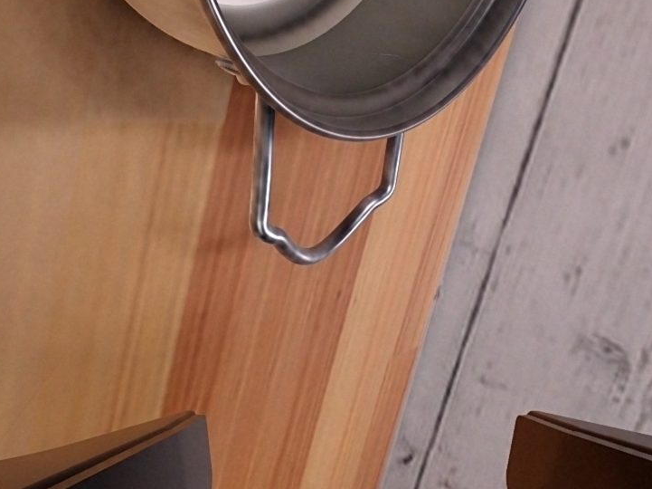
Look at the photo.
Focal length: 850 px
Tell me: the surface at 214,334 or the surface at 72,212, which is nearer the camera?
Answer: the surface at 72,212
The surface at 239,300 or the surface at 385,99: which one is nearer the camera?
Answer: the surface at 385,99
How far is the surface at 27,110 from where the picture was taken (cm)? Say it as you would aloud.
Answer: eleven centimetres
